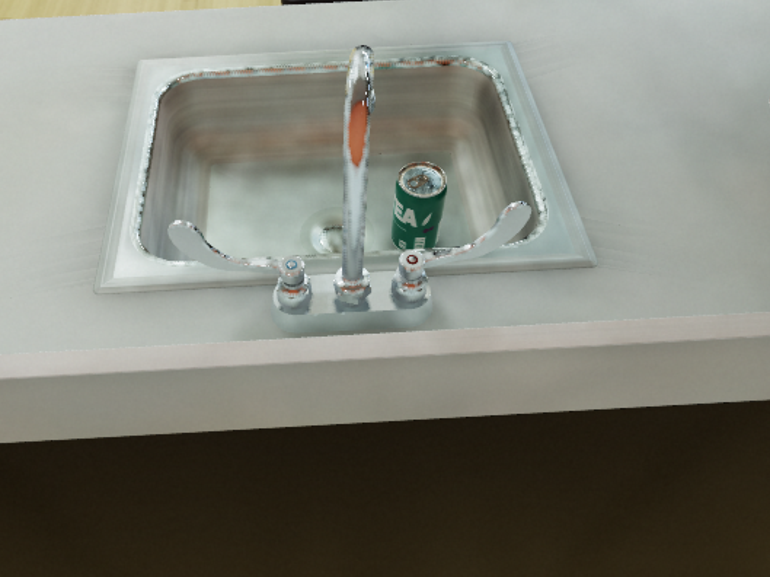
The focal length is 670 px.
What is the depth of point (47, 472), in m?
0.609
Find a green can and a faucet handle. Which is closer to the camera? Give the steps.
Green can: pixel (412, 216), depth ≈ 74.7 cm
Faucet handle: pixel (501, 233), depth ≈ 57.4 cm
Depths: 57.4 < 74.7
Closer to the camera: faucet handle
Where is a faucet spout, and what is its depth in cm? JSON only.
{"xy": [352, 175], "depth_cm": 47.5}
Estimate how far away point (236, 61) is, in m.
0.866
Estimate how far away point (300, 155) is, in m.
0.916
